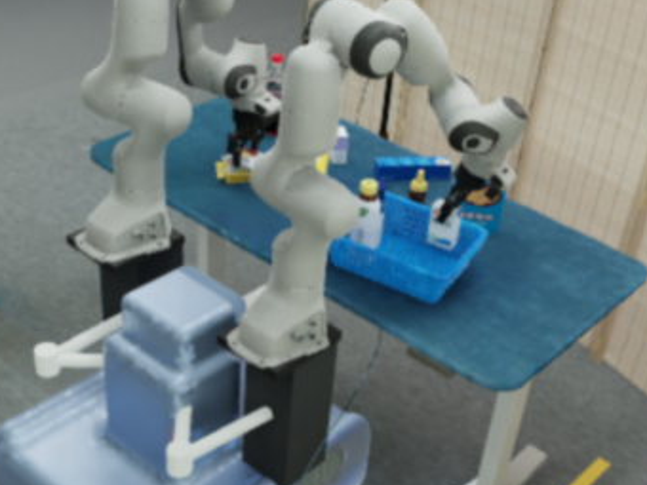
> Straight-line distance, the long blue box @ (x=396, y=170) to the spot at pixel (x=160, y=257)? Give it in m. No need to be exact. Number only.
0.7
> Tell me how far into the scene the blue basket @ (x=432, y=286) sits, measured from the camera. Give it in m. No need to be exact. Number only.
2.2
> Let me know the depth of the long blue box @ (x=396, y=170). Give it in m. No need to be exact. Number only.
2.7
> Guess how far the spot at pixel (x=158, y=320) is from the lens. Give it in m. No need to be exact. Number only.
2.1
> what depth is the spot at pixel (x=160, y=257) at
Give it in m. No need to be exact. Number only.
2.4
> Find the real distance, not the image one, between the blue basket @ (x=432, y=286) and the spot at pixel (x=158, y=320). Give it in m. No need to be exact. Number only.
0.6
